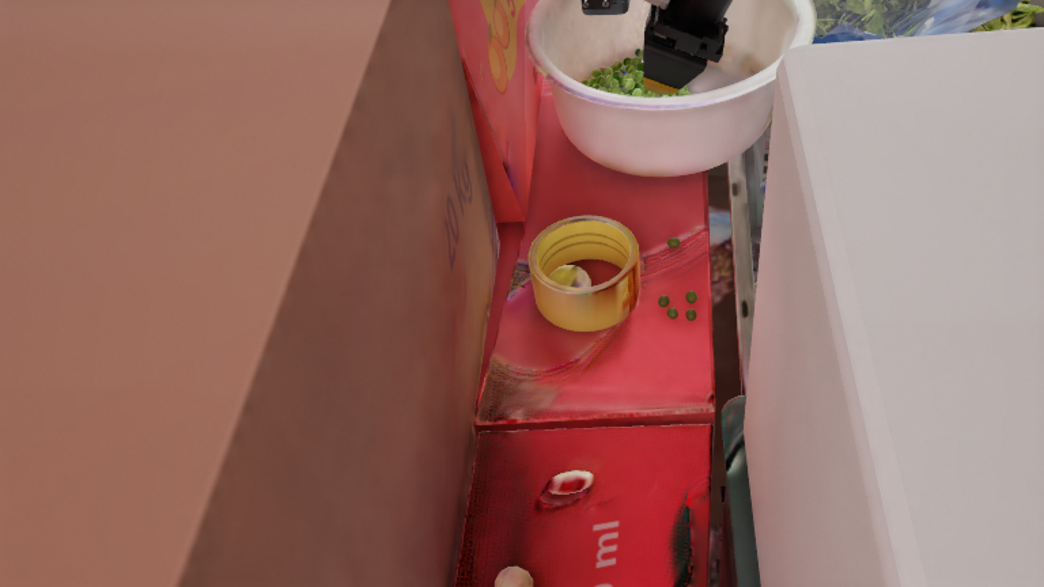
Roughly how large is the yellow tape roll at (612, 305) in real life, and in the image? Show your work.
True span ≈ 10.0 cm
Edge pixels: (582, 216), (587, 331)
Span in the image = √((587 - 582)² + (331 - 216)²) = 115 px
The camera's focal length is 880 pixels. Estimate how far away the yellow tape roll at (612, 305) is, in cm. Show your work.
Distance from the camera = focal length × true span / span in the image = 880 × 10.0 / 115 = 76.5 cm
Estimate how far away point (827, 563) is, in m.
0.309
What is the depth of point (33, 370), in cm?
34.2
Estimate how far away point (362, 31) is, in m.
0.480
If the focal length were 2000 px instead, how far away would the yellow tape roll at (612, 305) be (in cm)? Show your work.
Distance from the camera = focal length × true span / span in the image = 2000 × 10.0 / 115 = 173.9 cm
